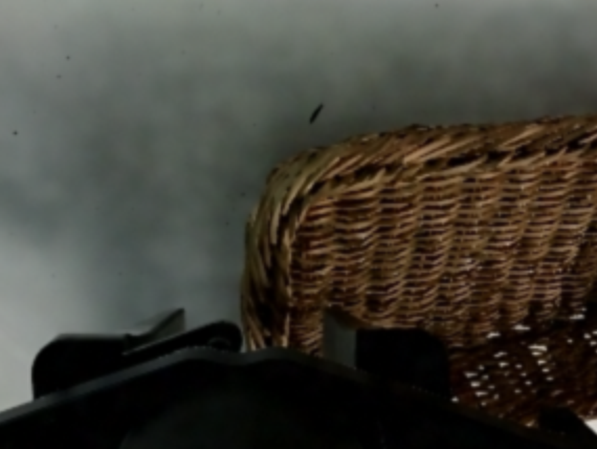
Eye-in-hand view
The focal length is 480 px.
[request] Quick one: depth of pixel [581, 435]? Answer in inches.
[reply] About 4.6 in.
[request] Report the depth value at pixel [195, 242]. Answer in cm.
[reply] I'd say 23.5 cm.
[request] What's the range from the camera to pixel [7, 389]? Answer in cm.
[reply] About 24.6 cm.
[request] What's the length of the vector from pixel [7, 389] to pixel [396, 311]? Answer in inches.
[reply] They're about 8.5 in apart.
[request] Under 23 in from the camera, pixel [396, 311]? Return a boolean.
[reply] true
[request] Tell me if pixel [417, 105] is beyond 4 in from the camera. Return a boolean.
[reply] true
